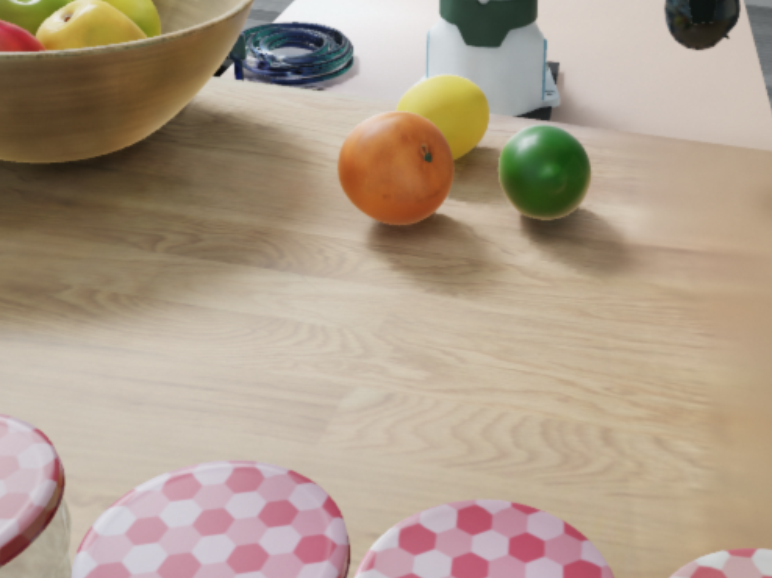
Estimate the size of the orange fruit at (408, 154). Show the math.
Physical span ~ 7.8 cm
Opposite edges: (356, 207), (437, 126)
Span in pixels = sqrt((437 - 356)**2 + (207 - 126)**2) = 115 px
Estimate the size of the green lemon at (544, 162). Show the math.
Physical span ~ 6.5 cm
Opposite edges: (544, 125), (544, 219)
Span in pixels = 219 - 125 = 94 px
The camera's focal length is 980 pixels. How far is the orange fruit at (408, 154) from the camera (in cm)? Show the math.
Depth = focal length * physical span / span in pixels = 980 * 7.8 / 115 = 66.5 cm
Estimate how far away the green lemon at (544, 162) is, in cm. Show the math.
Depth = focal length * physical span / span in pixels = 980 * 6.5 / 94 = 67.8 cm
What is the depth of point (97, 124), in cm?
67.6
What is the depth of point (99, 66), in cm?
62.7
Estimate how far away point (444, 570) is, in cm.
32.7
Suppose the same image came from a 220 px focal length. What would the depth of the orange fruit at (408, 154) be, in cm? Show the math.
Depth = focal length * physical span / span in pixels = 220 * 7.8 / 115 = 14.9 cm
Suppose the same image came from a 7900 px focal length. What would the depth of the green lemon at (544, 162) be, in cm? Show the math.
Depth = focal length * physical span / span in pixels = 7900 * 6.5 / 94 = 546.3 cm
